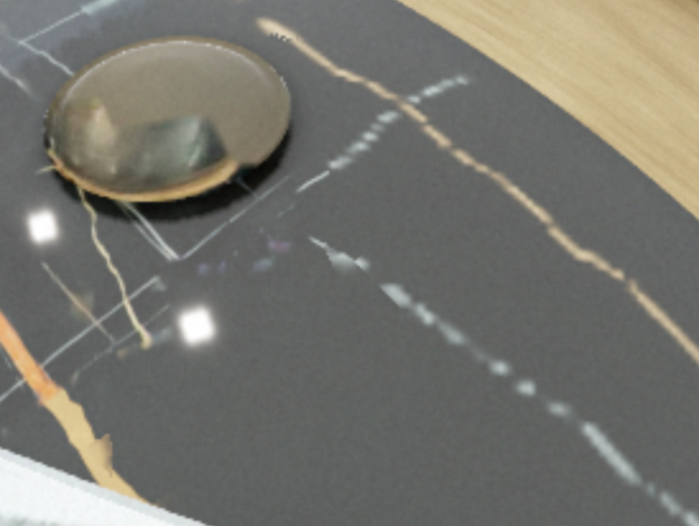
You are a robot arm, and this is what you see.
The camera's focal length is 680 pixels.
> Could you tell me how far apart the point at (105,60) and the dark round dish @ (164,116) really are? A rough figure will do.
~5 in
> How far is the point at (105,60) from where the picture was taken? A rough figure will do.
23 in from the camera.
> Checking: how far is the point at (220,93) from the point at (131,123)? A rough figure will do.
3 in or so.
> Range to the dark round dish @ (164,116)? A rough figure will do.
Roughly 20 in from the viewpoint.
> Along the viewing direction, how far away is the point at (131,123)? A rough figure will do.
Roughly 20 in from the viewpoint.
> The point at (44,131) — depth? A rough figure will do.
20 in from the camera.
